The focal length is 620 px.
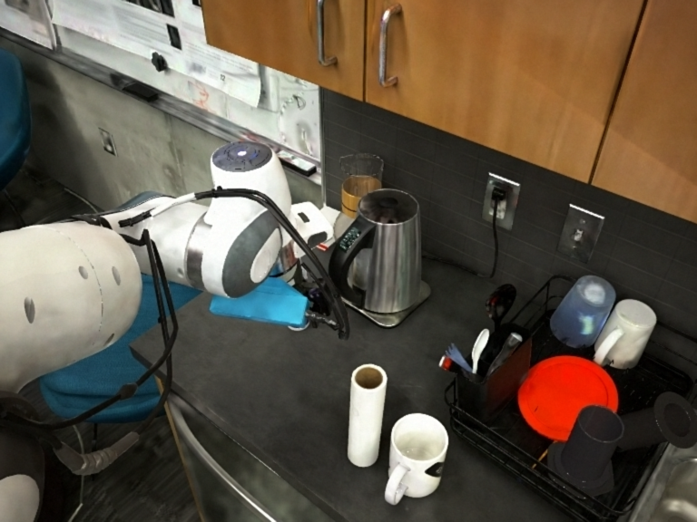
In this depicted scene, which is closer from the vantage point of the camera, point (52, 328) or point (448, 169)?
point (52, 328)

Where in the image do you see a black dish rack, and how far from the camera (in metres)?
(577, 489), 0.861 metres

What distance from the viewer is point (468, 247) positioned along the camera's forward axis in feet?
4.42

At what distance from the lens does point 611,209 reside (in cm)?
108.1

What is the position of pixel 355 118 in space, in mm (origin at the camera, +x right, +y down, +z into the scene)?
(15, -314, 1360)

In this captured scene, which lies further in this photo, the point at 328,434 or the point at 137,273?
the point at 328,434

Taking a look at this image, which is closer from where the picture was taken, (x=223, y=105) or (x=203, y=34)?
(x=203, y=34)

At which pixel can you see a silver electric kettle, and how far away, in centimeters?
(395,230), 113.9 centimeters

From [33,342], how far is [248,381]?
30.27 inches

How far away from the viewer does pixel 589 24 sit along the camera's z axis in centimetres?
65.2

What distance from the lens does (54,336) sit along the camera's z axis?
1.377ft

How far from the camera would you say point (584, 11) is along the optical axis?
648 mm

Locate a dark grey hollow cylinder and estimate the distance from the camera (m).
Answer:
[593, 468], 0.901 m

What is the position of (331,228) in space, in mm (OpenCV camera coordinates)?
(-23, -43, 831)

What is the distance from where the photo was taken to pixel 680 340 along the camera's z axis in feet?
3.70

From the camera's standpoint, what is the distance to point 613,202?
107.2 centimetres

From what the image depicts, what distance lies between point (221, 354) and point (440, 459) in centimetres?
48.7

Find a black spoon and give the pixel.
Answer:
[507,291]

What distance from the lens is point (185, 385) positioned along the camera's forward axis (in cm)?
114.7

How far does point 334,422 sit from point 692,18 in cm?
79.8

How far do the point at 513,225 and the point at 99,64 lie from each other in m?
1.72
